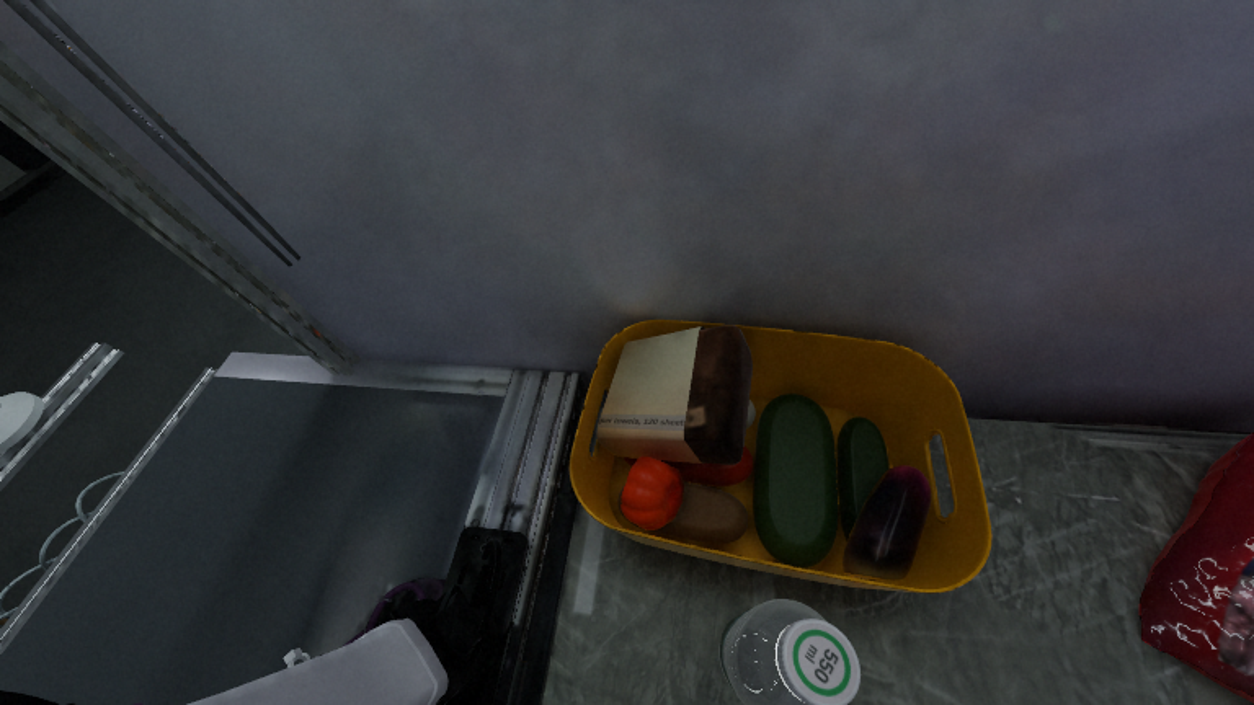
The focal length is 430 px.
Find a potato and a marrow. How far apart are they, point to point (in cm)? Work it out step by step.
Potato: at (709, 518), depth ≈ 39.8 cm
Marrow: at (787, 488), depth ≈ 40.5 cm
Offset in the image plane ≈ 7.9 cm
Depth offset = 40.5 - 39.8 = 0.7 cm
Distance = sqrt(offset in the image plane^2 + depth offset^2) = sqrt(7.9^2 + 0.7^2) = 7.9 cm
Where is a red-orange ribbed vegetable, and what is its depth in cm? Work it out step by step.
Location: (660, 506)
Edge pixels: (636, 525), (667, 463)
Span in the image = sqrt((667 - 636)^2 + (525 - 463)^2) = 69 px
Physical span ≈ 6.0 cm
Distance = focal length * physical span / span in the image = 430 * 6.0 / 69 = 37.4 cm
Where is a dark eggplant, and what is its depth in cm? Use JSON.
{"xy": [879, 526], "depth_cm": 33.7}
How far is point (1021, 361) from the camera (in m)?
0.418
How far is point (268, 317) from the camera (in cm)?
49.4
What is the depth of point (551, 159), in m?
0.304
